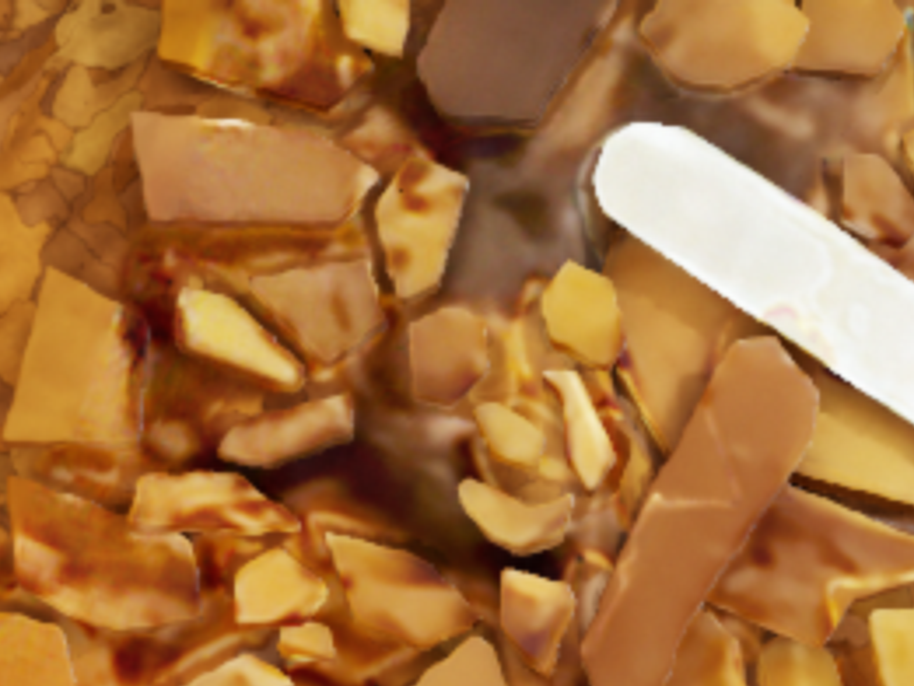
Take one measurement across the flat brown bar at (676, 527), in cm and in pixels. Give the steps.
Actual span ≈ 2.8 cm
Edge pixels: (641, 508), (731, 559)
Span in the image = sqrt((731 - 641)^2 + (559 - 508)^2) = 103 px
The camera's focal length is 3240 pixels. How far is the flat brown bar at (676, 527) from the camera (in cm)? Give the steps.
Depth = focal length * actual span / span in the image = 3240 * 2.8 / 103 = 88.1 cm
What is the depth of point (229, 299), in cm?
88.7
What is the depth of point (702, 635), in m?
0.881
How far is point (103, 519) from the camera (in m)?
0.898
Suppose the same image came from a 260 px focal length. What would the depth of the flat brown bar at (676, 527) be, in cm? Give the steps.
Depth = focal length * actual span / span in the image = 260 * 2.8 / 103 = 7.1 cm
